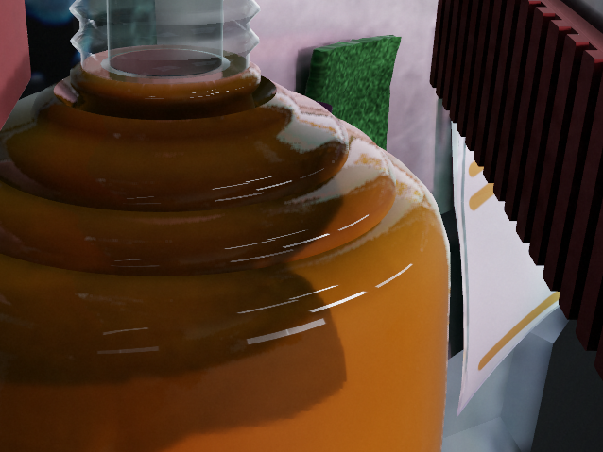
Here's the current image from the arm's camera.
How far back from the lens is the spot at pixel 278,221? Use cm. 11
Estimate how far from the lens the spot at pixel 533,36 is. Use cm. 8
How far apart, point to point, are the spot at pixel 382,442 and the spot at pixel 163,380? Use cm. 3
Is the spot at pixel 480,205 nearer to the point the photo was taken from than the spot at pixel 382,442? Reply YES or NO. NO
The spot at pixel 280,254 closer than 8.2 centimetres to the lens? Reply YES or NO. NO
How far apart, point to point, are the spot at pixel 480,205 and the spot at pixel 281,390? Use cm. 27
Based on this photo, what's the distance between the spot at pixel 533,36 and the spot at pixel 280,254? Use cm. 4
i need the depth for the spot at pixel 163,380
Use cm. 10
